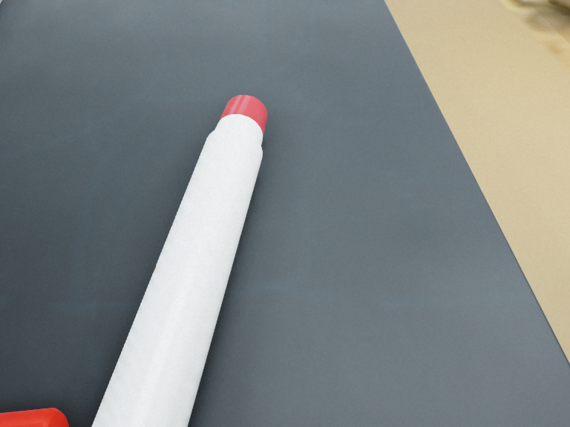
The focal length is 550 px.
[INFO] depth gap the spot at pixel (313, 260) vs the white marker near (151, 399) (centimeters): 4.2
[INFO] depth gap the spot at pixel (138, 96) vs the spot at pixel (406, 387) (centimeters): 8.1
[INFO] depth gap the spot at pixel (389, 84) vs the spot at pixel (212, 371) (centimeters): 8.1
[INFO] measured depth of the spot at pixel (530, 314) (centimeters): 12.4
